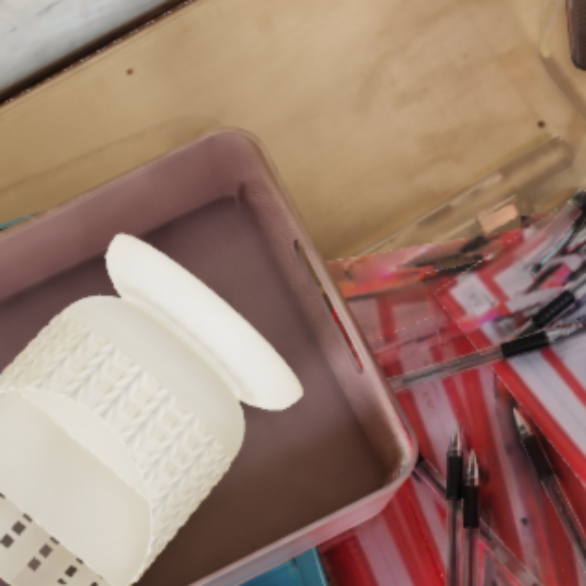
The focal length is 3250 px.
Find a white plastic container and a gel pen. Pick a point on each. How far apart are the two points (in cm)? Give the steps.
White plastic container: pixel (160, 387), depth ≈ 150.6 cm
Gel pen: pixel (516, 566), depth ≈ 164.3 cm
Difference across the image ≈ 19.0 cm
Depth difference = 164.3 − 150.6 = 13.7 cm
Distance = √(difference across the image² + depth difference²) = √(19.0² + 13.7²) = 23.4 cm
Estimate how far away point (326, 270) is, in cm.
157.1
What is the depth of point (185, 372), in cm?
151.3
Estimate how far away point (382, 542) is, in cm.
166.1
